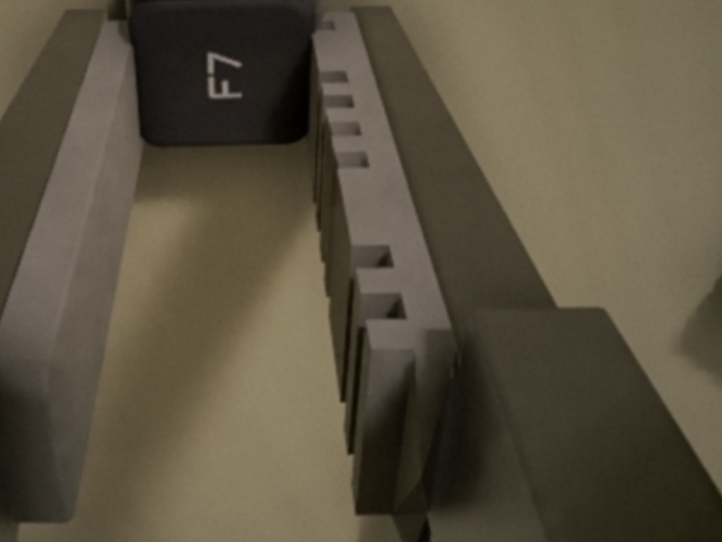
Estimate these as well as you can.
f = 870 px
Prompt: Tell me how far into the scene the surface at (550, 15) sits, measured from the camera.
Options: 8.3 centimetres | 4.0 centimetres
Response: 8.3 centimetres

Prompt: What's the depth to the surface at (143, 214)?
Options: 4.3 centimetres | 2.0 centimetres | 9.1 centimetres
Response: 9.1 centimetres

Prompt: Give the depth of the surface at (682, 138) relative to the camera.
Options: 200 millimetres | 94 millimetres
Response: 94 millimetres

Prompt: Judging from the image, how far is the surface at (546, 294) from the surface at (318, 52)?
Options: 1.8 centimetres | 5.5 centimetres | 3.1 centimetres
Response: 3.1 centimetres

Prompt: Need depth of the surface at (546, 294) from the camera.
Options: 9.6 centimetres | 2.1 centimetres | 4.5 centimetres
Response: 4.5 centimetres

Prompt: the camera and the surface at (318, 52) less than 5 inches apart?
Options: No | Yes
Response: Yes

